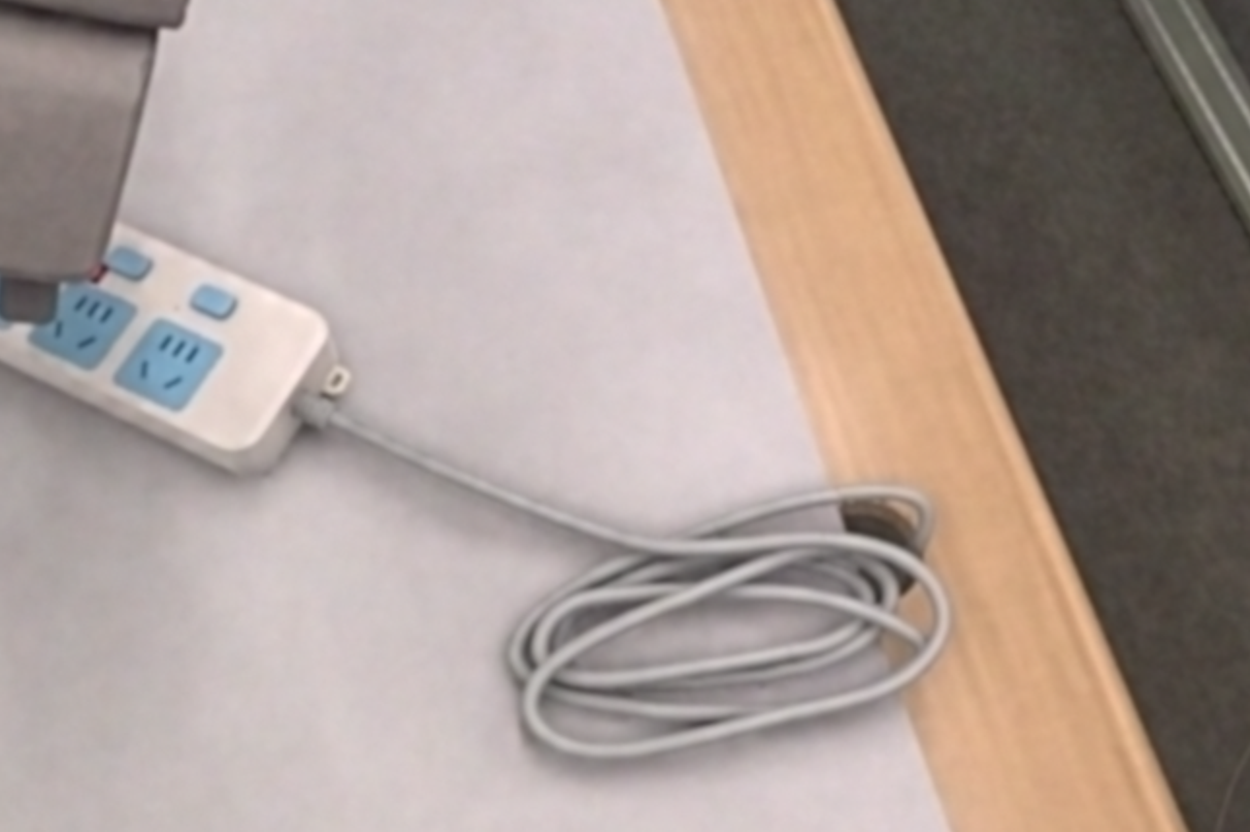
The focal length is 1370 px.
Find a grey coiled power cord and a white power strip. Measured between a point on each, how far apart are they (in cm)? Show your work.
Grey coiled power cord: at (693, 549), depth ≈ 54.2 cm
White power strip: at (183, 383), depth ≈ 55.9 cm
Offset across the image ≈ 21.9 cm
Depth offset = 55.9 − 54.2 = 1.7 cm
Distance = √(offset across the image² + depth offset²) = √(21.9² + 1.7²) = 22.0 cm
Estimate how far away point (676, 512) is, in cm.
57.2
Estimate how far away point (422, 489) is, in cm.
57.4
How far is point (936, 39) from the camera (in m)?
1.51
